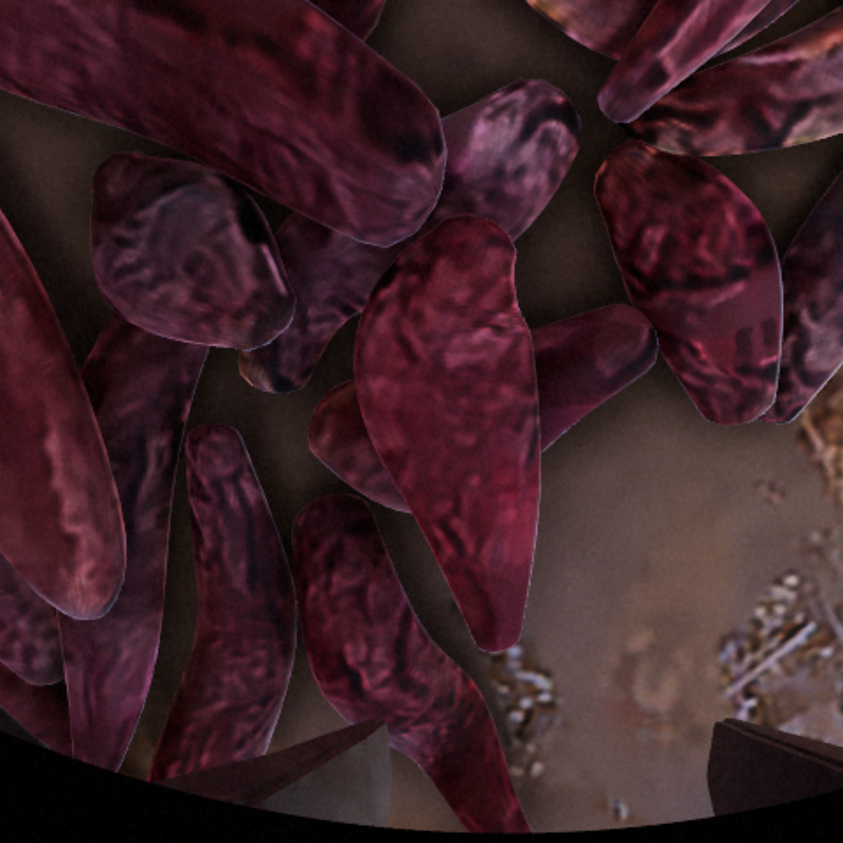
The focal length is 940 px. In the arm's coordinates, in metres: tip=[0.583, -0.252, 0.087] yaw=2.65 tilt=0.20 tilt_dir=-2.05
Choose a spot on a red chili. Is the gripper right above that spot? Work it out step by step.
Red chili: pixel (469, 404)
Spot straight below the gripper: (533, 483)
Error right in the image ≈ -0.013 m
Error up in the image ≈ 0.028 m
Image right, in the arm's axes = (cos(yaw), sin(yaw)) = (cos(2.65), sin(2.65)) = (-0.882, 0.472)
Image up, in the arm's axes = (-sin(yaw), cos(yaw)) = (-0.472, -0.882)
Move = error right × image right + error up × image up = -0.013 × (-0.882, 0.472) + 0.028 × (-0.472, -0.882) = (-0.002, -0.031) m
Goal = tip + move = (0.583, -0.252) + (-0.002, -0.031) = (0.581, -0.283) m
Distance to move = √((-0.002)² + (-0.031)²) = 0.031 m
Lined up (within 0.02 m)? 0.031 ≥ 0.02, so no
